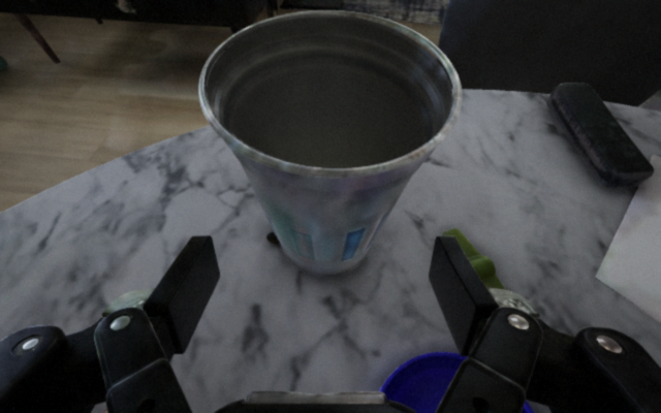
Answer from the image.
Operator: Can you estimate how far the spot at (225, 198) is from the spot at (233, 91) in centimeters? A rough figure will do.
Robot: 12
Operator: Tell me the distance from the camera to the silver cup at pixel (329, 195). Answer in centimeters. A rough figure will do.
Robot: 11
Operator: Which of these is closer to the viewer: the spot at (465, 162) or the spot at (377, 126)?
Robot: spot at (377, 126)
